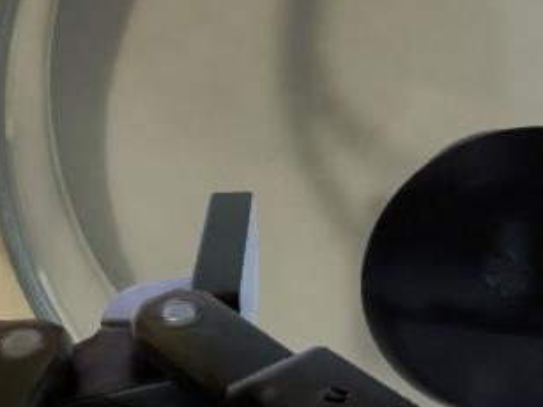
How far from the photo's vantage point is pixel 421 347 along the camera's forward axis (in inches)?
5.81

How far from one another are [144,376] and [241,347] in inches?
0.54

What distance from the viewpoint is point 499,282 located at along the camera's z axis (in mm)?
142

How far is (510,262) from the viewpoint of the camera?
14.0 cm

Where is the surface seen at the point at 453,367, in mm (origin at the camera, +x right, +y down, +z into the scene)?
(30, 27, 149)

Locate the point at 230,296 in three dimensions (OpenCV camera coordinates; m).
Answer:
(-0.005, 0.013, 0.123)

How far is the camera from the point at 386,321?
147mm

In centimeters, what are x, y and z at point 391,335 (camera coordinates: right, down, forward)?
(2.0, 2.2, 14.7)

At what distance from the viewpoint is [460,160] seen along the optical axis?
13.8cm

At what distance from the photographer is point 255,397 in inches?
3.65

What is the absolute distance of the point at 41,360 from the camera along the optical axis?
10.6 centimetres

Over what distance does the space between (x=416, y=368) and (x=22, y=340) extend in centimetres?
6.8

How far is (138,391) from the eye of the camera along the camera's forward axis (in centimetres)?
11.0

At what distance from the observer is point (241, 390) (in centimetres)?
9.5
